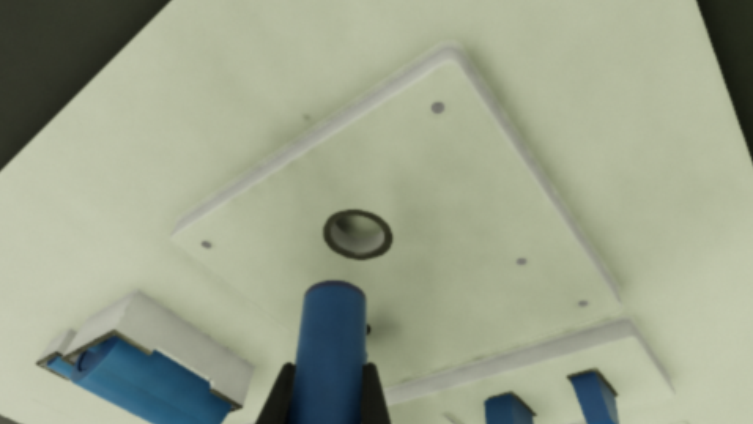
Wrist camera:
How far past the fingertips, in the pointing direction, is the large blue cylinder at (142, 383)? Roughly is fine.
6 centimeters or so.
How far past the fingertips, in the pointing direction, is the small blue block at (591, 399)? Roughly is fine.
5 centimeters or so.
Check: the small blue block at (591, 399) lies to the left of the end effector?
nope
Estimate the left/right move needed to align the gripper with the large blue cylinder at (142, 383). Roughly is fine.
About 8 centimeters left.
